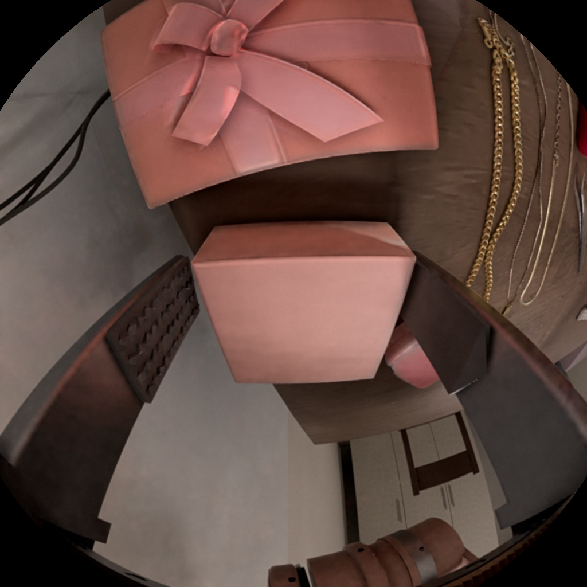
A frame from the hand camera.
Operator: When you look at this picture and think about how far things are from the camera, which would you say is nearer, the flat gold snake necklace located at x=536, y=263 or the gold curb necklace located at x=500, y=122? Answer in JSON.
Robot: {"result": "gold curb necklace"}
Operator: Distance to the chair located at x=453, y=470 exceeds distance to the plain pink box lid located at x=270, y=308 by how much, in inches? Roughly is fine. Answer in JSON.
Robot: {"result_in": 28}
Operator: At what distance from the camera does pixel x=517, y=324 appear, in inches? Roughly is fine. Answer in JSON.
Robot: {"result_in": 6}
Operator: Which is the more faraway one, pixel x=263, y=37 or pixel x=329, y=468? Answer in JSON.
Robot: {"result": "pixel x=329, y=468"}
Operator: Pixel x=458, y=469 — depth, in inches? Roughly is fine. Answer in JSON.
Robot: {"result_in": 31}
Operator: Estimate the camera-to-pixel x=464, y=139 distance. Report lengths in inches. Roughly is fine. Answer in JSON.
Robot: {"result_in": 3}
